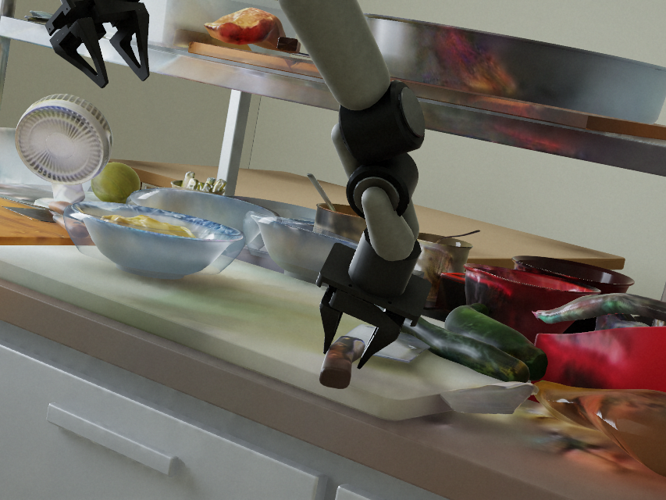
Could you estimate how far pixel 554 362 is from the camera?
4.965 feet

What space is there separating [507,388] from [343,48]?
0.407m

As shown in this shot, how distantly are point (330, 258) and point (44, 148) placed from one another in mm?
1038

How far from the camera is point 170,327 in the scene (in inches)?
58.86

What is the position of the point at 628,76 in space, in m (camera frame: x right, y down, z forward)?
(0.377, -0.222, 1.823)

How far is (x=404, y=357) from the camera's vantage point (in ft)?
4.819

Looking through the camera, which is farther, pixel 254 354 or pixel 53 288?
pixel 53 288

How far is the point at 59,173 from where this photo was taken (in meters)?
2.291

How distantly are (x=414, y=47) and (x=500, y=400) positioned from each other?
616mm

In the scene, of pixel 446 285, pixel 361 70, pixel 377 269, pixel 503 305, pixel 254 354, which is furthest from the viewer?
pixel 446 285

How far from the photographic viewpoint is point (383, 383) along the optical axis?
4.529 feet

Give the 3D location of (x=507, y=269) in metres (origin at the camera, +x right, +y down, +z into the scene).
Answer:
(0.231, 0.026, 1.896)

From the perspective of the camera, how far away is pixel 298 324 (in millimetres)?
1596

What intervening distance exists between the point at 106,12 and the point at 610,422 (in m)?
0.763

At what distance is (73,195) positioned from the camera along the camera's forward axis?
2296 mm

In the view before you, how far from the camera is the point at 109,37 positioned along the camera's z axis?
86.35 inches

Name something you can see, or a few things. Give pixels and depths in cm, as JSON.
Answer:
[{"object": "white desk fan", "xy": [78, 151], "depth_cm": 226.6}, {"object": "large metal basin", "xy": [522, 67], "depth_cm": 178.2}, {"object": "lumpy red food", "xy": [268, 33], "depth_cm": 209.3}, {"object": "silver cleaver", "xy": [344, 349], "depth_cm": 139.0}]

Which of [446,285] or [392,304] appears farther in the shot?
[446,285]
